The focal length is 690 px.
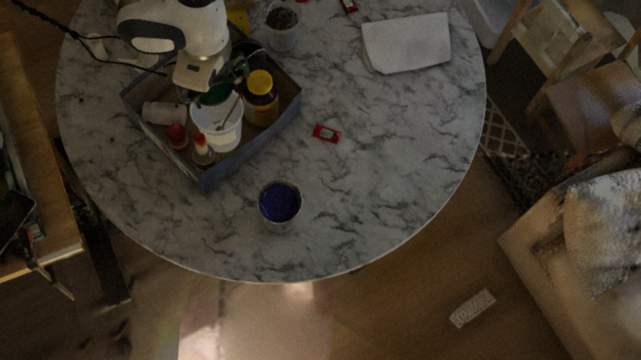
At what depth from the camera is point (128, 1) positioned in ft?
3.660

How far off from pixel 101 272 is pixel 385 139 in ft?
3.307

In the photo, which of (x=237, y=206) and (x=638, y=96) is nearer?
(x=237, y=206)

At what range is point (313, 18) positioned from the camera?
1.762 m

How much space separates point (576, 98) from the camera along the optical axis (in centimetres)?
225.6

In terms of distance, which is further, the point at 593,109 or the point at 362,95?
the point at 593,109

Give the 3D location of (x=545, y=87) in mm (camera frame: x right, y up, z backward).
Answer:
(759, 314, -2341)

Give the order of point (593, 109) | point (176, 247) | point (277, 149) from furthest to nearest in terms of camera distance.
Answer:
point (593, 109) → point (277, 149) → point (176, 247)

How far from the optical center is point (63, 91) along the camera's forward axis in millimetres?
1652

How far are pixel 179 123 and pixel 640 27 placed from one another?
1487mm

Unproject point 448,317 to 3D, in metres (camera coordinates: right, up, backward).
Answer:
(0.417, -0.447, -2.258)

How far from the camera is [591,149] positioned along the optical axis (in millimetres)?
2190

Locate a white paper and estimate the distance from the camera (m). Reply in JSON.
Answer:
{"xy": [411, 34], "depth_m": 1.749}

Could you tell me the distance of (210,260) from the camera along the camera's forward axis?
1521mm

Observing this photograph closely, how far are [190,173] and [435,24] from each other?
0.733 metres

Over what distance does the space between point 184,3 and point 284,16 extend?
60.0 cm

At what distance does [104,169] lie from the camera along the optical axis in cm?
158.5

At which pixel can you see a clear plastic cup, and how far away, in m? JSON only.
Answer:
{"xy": [283, 40], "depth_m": 1.660}

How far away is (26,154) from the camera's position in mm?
1619
